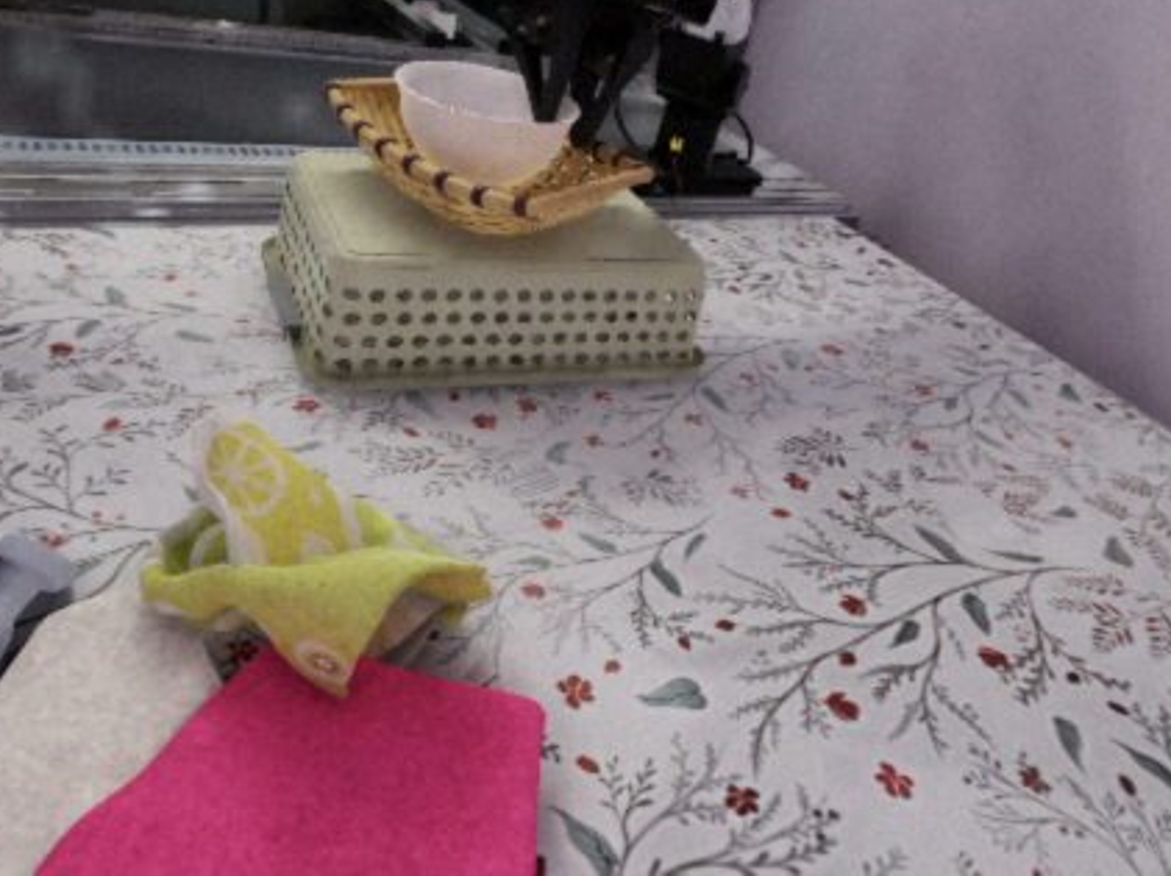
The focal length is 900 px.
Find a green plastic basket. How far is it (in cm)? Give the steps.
Position in the image: (607, 243)
Edge pixels: (267, 271), (706, 271)
Span in the image = 706 − 267 = 439 px
Actual span ≈ 30.2 cm
Distance from the camera = focal length × actual span ÷ span in the image = 900 × 30.2 ÷ 439 = 61.9 cm
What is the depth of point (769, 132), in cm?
118.2
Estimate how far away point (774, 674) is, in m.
0.429
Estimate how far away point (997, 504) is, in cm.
59.3
